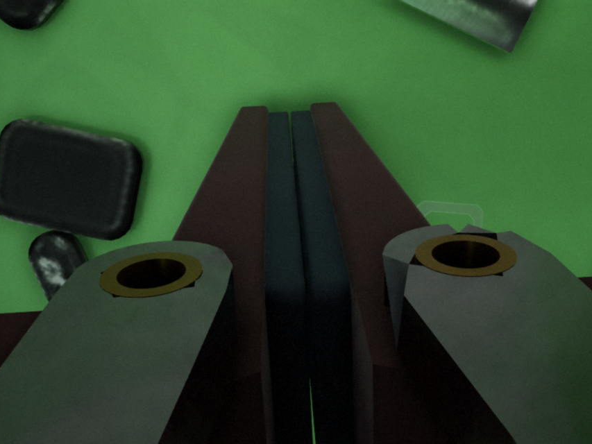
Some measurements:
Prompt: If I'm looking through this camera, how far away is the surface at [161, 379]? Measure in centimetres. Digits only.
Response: 3

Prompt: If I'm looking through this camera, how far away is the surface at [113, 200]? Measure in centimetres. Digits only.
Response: 11

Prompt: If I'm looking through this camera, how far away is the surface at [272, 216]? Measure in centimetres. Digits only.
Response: 7

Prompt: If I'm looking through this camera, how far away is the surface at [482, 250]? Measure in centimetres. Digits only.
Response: 4

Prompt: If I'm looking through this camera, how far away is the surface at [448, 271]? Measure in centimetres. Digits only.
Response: 4

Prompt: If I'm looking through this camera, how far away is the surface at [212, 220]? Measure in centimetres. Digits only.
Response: 6

